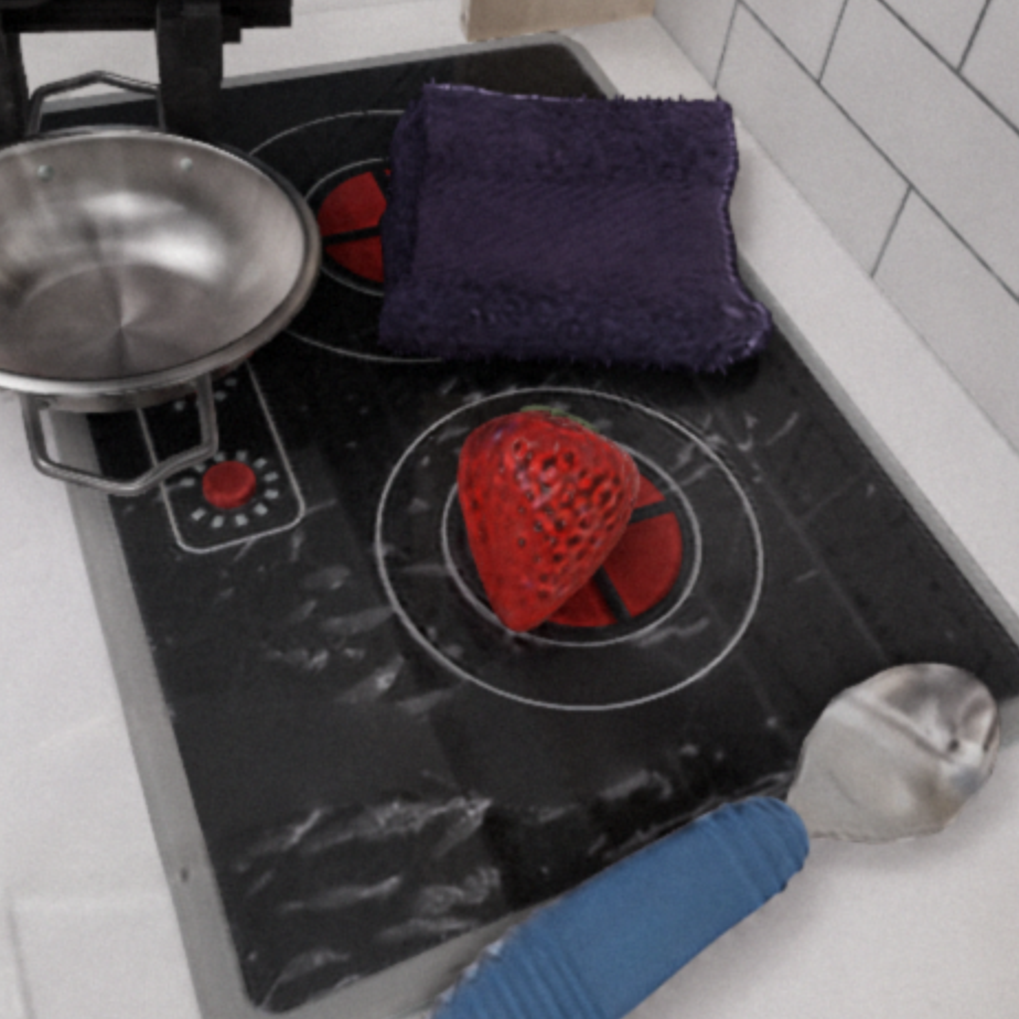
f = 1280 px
Input: Hey, how wide's the strawberry?
Output: approximately 4.0 cm
Input: Hey, how wide's the purple cloth?
Output: approximately 9.9 cm
Input: Where along the depth axis is the blue handled spoon, counting from the camera?
Output: approximately 22.5 cm
